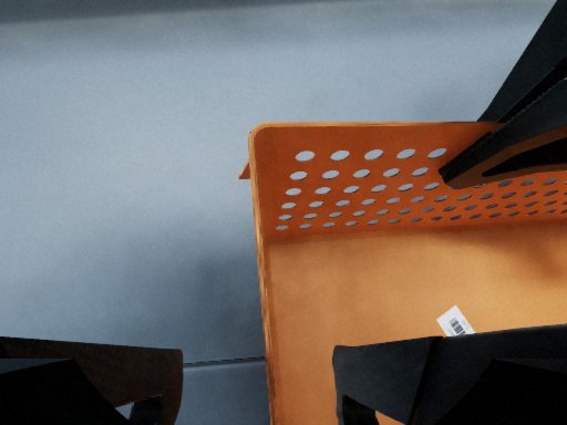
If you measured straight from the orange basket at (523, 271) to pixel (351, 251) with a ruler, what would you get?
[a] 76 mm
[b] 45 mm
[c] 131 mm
c
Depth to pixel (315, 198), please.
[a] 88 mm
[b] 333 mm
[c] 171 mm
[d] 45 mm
c
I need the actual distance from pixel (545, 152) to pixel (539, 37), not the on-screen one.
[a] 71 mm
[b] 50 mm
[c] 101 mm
b
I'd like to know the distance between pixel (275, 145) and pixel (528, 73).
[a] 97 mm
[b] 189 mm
a
